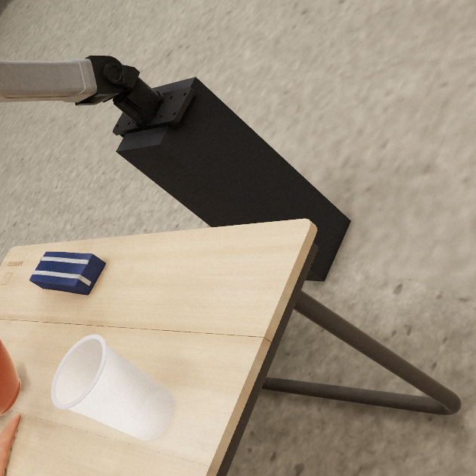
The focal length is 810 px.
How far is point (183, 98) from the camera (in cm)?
132.7
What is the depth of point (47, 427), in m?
1.105
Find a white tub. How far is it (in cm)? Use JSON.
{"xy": [113, 395], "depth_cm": 86.7}
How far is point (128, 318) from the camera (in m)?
1.107
